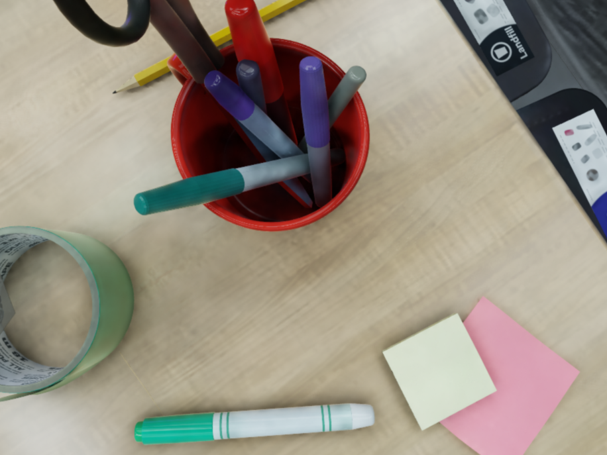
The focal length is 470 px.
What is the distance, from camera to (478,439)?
0.28m

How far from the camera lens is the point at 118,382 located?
0.929ft

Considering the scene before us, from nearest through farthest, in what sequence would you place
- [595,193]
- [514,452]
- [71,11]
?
1. [71,11]
2. [514,452]
3. [595,193]

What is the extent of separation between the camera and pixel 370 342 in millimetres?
286

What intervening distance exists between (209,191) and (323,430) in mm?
161

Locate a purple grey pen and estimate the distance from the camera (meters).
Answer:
(272, 134), 0.232 meters

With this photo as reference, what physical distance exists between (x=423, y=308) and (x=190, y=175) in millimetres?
164

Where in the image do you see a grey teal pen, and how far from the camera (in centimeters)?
[266, 175], 22.3 centimeters

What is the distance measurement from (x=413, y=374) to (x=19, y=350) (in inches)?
9.25

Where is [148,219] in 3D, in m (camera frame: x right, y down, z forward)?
(-0.095, -0.005, 0.290)

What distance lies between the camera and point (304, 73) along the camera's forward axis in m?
0.19

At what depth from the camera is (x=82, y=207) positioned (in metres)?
0.29

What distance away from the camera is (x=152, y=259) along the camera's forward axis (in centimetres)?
28.8

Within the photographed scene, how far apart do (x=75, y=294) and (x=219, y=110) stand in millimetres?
142

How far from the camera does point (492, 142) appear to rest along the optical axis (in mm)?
294

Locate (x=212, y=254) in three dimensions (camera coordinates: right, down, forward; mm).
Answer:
(-56, 17, 288)

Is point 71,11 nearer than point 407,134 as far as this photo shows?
Yes

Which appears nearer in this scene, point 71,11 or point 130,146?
point 71,11

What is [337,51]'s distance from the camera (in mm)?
297
